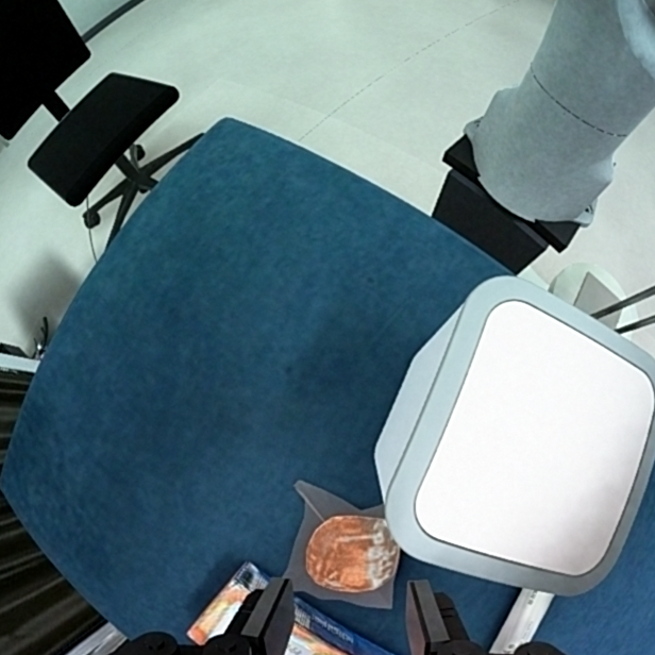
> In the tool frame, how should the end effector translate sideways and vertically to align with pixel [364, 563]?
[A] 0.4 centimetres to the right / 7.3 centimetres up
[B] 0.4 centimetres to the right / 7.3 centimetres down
[B]
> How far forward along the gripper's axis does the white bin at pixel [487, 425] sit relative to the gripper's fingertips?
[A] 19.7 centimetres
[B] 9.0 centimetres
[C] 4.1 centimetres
[C]
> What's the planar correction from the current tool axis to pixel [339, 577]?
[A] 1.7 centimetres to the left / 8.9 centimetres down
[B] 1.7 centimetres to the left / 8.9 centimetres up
[A]
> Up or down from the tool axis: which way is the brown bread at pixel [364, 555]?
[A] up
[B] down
[B]
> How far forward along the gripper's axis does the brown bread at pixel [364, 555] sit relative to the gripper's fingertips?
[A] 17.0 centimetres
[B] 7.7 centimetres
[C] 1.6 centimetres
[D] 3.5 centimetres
[A]
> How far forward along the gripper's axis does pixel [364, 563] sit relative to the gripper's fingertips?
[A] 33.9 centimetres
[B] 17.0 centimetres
[B]
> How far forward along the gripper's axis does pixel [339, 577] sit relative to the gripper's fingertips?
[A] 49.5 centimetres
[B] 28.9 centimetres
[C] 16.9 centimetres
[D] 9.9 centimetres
[C]
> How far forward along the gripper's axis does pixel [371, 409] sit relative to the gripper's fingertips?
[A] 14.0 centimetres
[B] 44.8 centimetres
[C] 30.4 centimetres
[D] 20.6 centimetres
[D]
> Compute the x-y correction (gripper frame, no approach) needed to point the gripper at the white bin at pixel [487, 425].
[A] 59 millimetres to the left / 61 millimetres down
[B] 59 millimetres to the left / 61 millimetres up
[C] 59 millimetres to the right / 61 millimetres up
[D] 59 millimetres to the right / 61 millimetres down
[C]
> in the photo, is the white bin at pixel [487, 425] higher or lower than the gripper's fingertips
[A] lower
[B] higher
[B]
